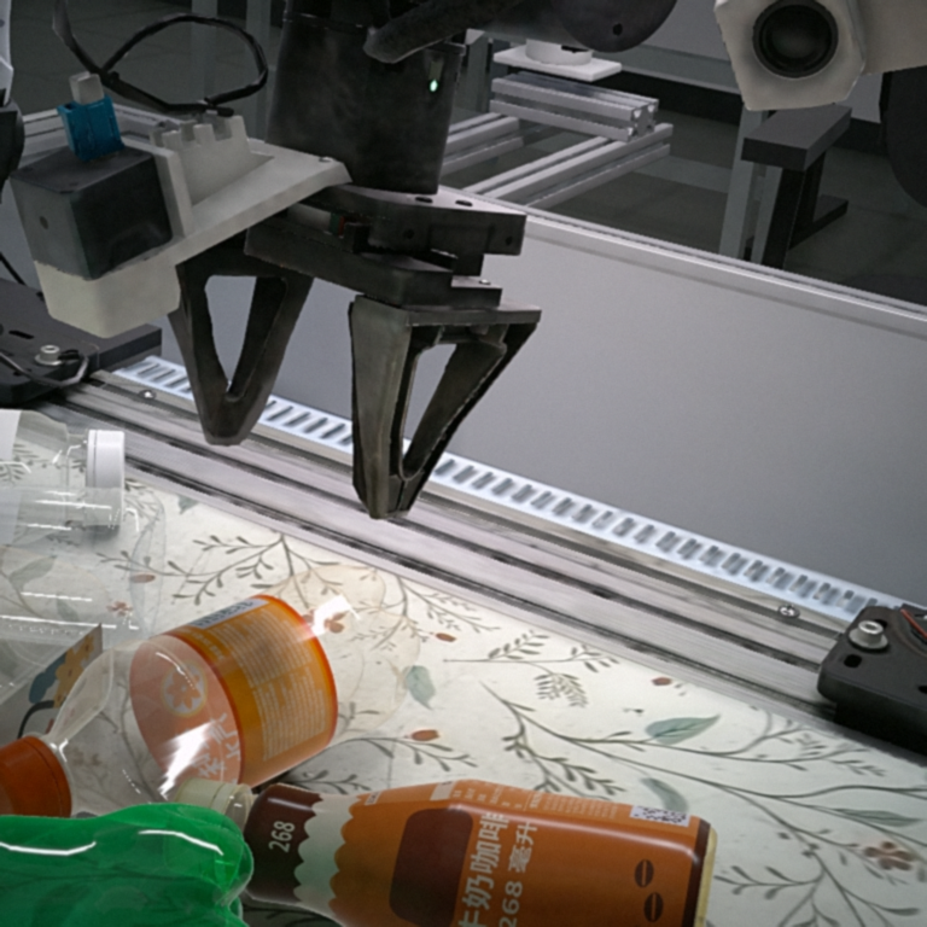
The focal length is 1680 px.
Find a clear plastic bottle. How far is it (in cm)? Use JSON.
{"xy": [188, 703], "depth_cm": 52.0}
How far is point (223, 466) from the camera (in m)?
0.803
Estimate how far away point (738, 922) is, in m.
0.534
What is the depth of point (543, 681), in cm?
65.5
